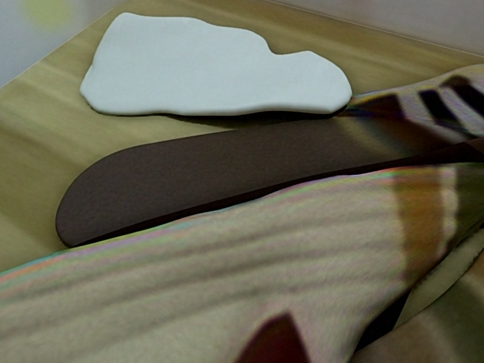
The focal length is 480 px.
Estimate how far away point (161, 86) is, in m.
0.259
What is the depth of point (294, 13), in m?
0.316
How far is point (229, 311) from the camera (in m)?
0.147
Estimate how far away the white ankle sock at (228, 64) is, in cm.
27.7
